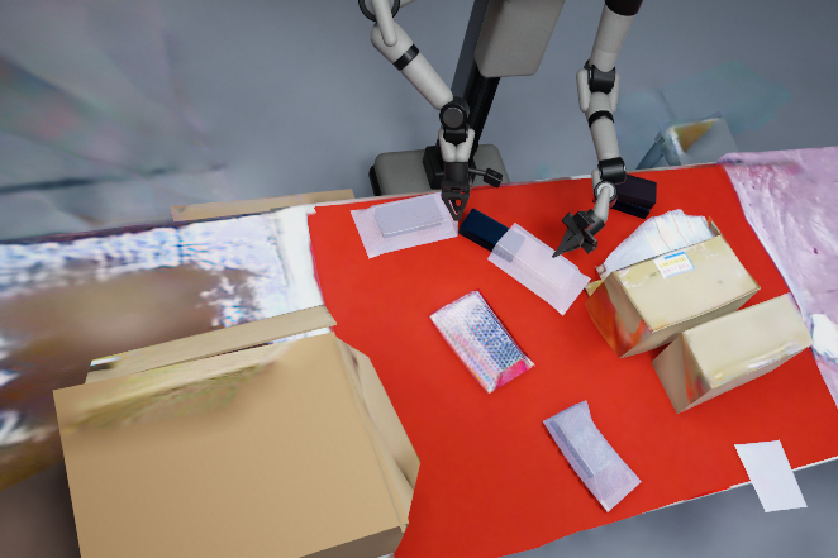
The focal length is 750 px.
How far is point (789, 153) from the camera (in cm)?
230.1
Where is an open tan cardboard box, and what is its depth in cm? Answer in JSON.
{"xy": [710, 291], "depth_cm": 177.5}
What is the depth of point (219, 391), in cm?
130.0
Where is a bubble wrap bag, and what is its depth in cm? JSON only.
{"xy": [553, 286], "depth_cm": 183.3}
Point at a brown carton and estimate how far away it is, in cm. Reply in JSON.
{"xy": [296, 423], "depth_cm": 130.7}
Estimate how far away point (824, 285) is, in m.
2.10
